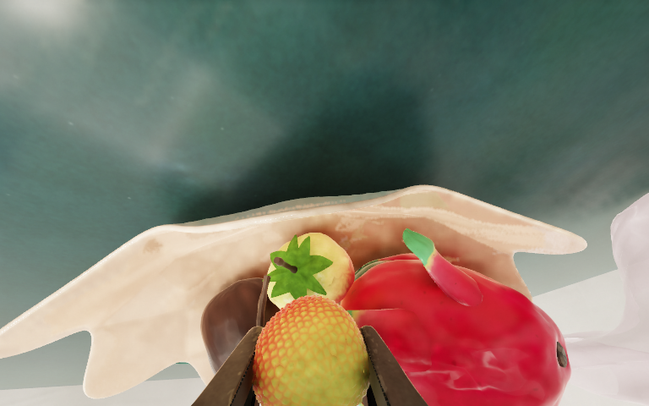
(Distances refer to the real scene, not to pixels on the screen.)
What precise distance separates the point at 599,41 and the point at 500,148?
5.2 cm

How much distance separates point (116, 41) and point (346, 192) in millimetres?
111

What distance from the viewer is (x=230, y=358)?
0.228 ft

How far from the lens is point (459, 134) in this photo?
118 mm

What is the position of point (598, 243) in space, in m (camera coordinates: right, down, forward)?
(0.316, 0.046, 0.266)

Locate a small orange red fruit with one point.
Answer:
[324, 356]

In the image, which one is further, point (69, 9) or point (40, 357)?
point (40, 357)

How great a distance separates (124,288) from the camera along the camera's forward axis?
94mm

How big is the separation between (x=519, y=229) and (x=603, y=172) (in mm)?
155

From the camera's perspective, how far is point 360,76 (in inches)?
3.53

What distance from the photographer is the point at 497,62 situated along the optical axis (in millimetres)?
94

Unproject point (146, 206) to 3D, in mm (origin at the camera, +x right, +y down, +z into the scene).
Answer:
(-94, 2, 122)

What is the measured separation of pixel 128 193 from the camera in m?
0.113

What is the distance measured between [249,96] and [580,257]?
424 mm

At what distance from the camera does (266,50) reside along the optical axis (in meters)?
0.079

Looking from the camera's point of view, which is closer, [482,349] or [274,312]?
[482,349]

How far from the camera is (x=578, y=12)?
0.085 m
